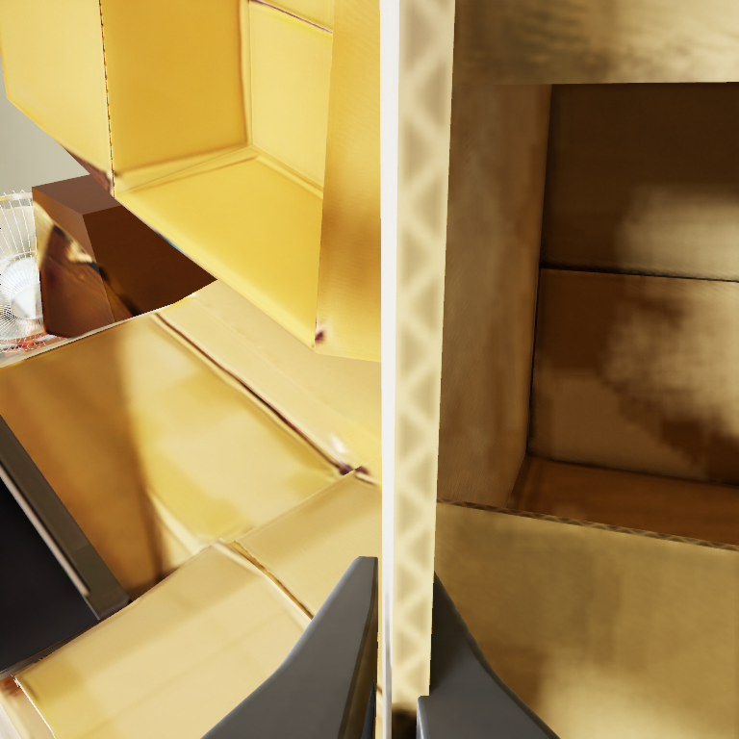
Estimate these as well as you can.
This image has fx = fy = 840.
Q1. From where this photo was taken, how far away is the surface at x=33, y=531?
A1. 0.561 m

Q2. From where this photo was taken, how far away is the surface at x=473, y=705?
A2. 0.071 m

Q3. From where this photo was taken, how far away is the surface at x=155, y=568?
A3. 0.609 m

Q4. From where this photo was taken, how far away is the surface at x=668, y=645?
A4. 0.240 m

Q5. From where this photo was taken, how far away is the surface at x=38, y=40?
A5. 0.749 m

